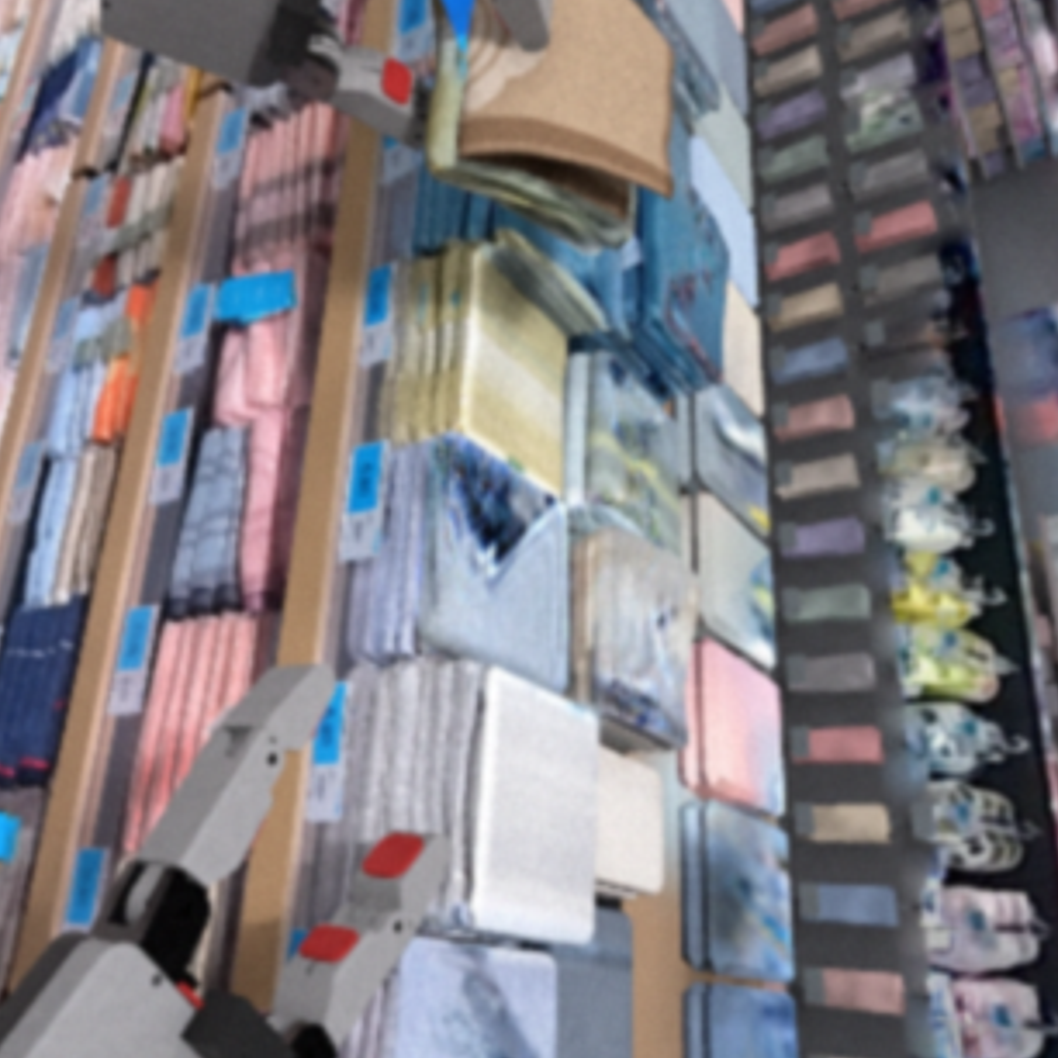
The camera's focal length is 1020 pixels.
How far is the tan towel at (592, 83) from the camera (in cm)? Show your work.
Real size: about 14.5 cm
Edge pixels: (466, 35), (673, 114)
Apparent size = sqrt((673 - 466)^2 + (114 - 35)^2) = 222 px
Depth = focal length * real size / apparent size = 1020 * 14.5 / 222 = 66.6 cm
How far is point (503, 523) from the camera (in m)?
0.78
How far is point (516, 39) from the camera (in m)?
0.60
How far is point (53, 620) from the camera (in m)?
1.04
